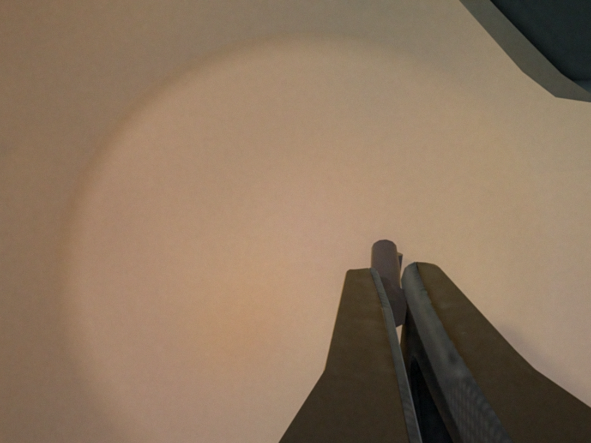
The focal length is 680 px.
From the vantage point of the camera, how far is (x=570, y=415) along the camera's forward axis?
0.219ft

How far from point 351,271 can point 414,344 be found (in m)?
0.016

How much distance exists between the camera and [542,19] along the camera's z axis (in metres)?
0.020

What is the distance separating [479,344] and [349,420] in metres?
0.024

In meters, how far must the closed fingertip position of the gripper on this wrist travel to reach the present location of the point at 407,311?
0.007

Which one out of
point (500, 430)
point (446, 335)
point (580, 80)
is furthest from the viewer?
point (446, 335)

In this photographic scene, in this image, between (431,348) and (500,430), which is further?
(431,348)

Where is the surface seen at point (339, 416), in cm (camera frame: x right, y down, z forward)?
(0.4, 1.9, 6.7)

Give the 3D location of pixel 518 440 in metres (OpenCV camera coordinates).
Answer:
(0.020, 0.020, 0.063)

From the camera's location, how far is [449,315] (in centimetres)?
9.0

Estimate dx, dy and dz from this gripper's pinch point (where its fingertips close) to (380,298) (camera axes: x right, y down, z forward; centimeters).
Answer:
(-0.3, -0.1, -1.7)

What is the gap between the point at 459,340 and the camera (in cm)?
8.3

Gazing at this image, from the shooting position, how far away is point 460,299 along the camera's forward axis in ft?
0.311

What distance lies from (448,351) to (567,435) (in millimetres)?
19

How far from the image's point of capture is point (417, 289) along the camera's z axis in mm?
98

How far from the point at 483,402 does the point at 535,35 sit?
0.055 m

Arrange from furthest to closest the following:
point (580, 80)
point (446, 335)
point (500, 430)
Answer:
1. point (446, 335)
2. point (500, 430)
3. point (580, 80)

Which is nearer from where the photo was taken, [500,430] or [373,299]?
[500,430]

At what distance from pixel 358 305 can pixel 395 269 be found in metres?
0.022

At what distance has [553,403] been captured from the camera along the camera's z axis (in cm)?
6.9

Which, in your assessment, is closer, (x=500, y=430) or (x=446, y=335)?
(x=500, y=430)

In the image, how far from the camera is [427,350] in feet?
0.295

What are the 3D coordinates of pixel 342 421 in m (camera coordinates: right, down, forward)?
(0.005, 0.019, 0.066)

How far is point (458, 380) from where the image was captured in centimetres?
7.5

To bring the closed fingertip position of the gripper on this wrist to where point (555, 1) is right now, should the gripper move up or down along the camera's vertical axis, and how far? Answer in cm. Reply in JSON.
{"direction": "up", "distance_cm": 1.8}
